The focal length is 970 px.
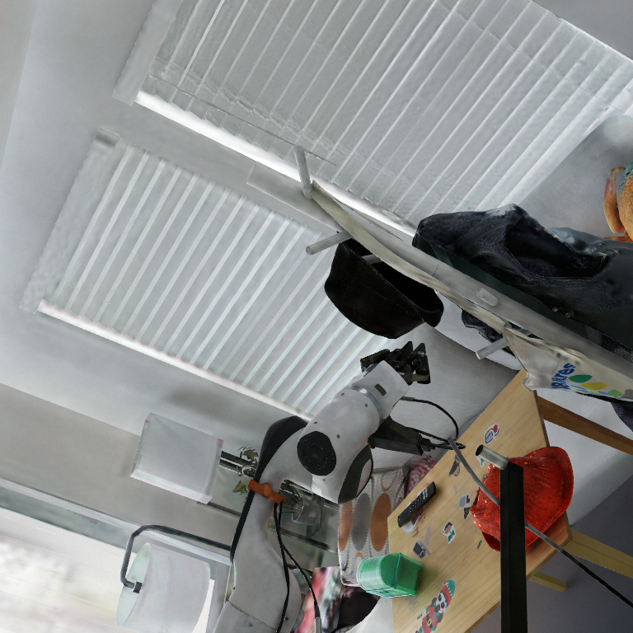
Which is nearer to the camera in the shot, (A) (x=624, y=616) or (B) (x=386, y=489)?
(A) (x=624, y=616)

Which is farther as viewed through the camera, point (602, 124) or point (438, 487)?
point (602, 124)

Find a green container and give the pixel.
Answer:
(376, 570)

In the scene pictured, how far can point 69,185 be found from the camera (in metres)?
3.164

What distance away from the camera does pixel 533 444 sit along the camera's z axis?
80.02 inches

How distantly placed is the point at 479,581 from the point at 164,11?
172.4 cm

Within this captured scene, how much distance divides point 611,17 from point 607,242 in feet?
3.571

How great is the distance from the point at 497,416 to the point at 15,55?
161.6 cm

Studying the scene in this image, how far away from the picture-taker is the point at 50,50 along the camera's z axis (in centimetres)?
281.5

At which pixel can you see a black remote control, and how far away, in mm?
[417, 505], 2361 mm

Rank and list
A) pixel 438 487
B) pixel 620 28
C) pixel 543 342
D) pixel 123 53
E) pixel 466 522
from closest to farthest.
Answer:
pixel 543 342
pixel 466 522
pixel 438 487
pixel 620 28
pixel 123 53

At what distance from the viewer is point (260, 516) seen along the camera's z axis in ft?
5.101

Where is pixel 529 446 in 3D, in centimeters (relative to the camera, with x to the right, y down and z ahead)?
(45.1, 27.5, 204.4)

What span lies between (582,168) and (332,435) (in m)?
1.592

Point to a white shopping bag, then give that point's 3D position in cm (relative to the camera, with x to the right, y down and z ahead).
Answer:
[542,356], at (41.2, 7.3, 176.2)

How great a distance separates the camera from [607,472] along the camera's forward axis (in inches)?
105.92

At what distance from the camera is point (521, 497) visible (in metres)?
1.028

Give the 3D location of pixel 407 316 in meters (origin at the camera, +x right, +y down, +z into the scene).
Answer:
(0.168, 0.001, 1.788)

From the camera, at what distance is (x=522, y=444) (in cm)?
207.3

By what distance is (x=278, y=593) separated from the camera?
58.26 inches
